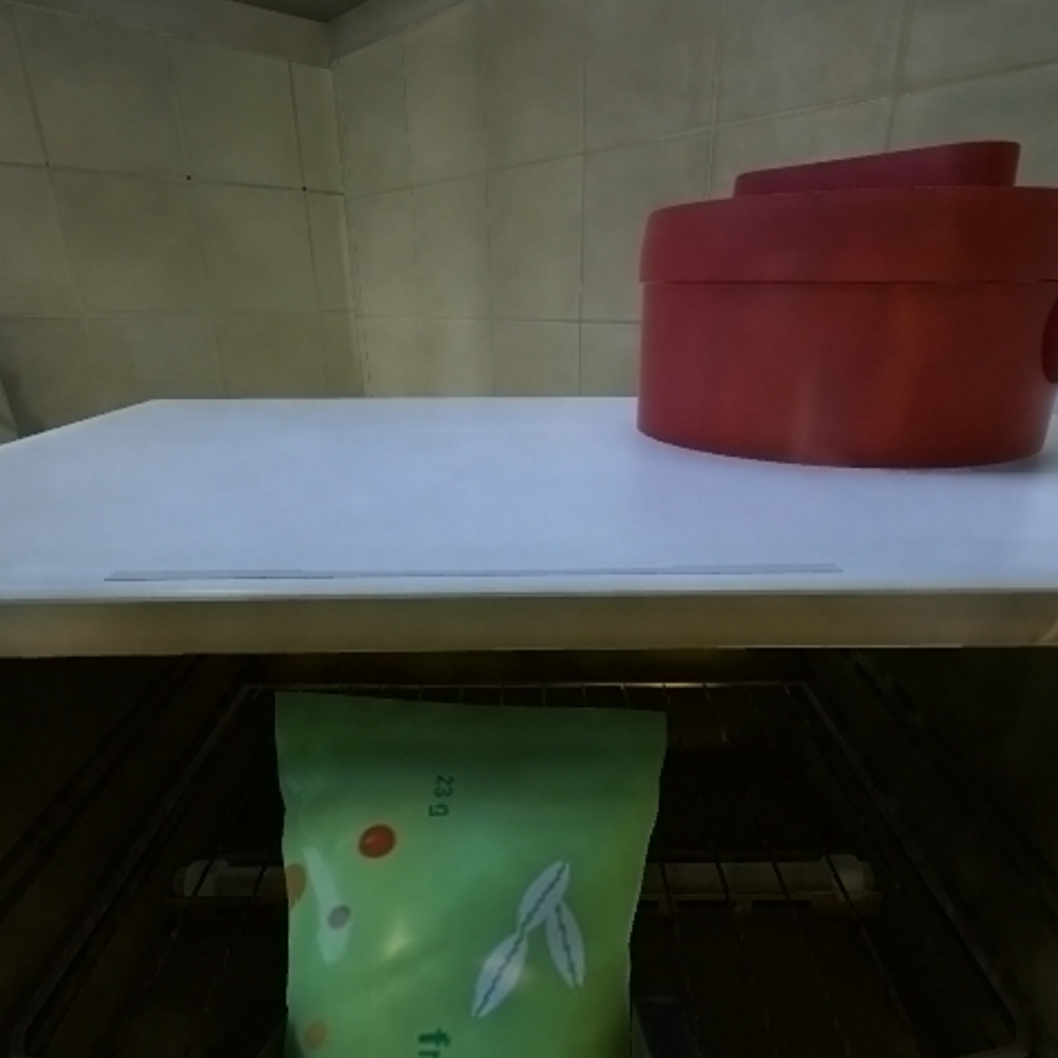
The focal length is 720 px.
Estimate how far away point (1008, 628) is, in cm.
12.0
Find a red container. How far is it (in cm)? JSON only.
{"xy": [739, 313], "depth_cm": 17.9}
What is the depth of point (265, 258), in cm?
72.2
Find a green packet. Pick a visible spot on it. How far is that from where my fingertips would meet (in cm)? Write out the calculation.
Where the fingertips would meet: at (470, 1044), depth: about 11.9 cm
Green packet: at (438, 963), depth: about 10.6 cm
Forward = object depth - fingertip depth = 10.6 - 11.9 = -1.3 cm
Right of the fingertips: about -0.4 cm
Down from the fingertips: about -1.9 cm
Straight-line distance = sqrt(forward^2 + right^2 + down^2) = sqrt((-1.3)^2 + (-0.4)^2 + (-1.9)^2) = 2.3 cm
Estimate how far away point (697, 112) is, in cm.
44.8
